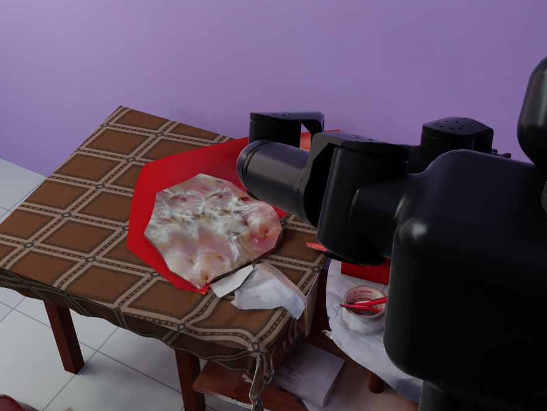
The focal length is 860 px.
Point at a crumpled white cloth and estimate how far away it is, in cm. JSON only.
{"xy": [270, 291], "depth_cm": 170.5}
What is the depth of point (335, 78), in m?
1.94
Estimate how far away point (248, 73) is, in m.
2.07
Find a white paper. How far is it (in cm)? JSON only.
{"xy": [232, 284], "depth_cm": 173.6}
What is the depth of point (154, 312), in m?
1.70
